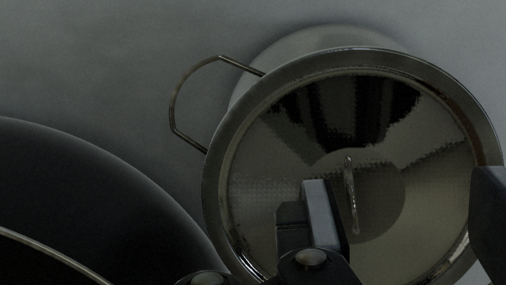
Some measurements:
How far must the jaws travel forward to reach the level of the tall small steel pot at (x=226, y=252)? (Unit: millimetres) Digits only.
55
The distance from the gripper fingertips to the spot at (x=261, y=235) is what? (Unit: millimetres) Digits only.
75
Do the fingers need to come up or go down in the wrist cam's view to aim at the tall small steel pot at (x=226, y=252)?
down
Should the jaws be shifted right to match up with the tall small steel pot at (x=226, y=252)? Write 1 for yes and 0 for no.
0
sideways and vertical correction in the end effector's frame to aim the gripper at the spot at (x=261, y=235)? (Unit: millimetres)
left 32, down 37
